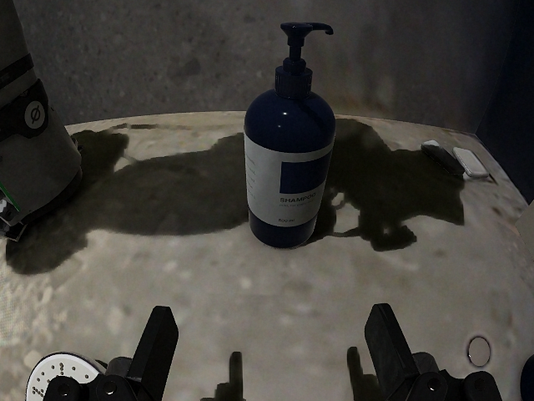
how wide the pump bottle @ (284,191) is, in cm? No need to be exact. roughly 7 cm
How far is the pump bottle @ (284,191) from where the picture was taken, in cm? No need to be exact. roughly 20 cm
